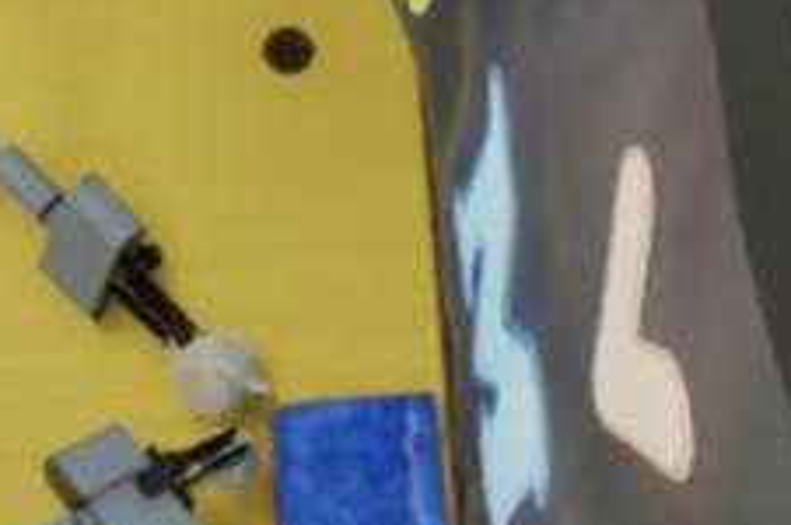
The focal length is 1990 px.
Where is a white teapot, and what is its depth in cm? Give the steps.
Pixel: (232, 362)
Opposite edges: (175, 386), (254, 346)
Size in pixels = √((254 - 175)² + (386 - 346)²) = 89 px
Actual size ≈ 9.4 cm
Distance = focal length · actual size / size in pixels = 1990 · 9.4 / 89 = 210.2 cm
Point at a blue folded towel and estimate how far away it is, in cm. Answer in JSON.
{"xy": [330, 488], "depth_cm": 215.2}
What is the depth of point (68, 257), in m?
2.119
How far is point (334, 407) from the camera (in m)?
2.175
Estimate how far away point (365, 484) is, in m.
2.149
